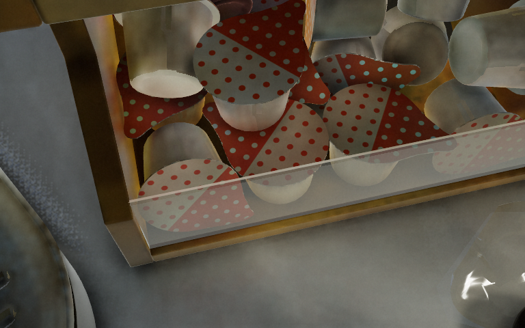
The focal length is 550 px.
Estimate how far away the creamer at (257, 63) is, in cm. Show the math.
Actual size: about 3.7 cm
Edge pixels: (243, 14), (275, 122)
Size in the image = sqrt((275 - 243)^2 + (122 - 14)^2) = 113 px
Distance from the camera = focal length * actual size / size in the image = 550 * 3.7 / 113 = 18.0 cm
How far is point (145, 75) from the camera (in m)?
0.173
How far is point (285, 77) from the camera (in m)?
0.169
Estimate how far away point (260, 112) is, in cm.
17.7
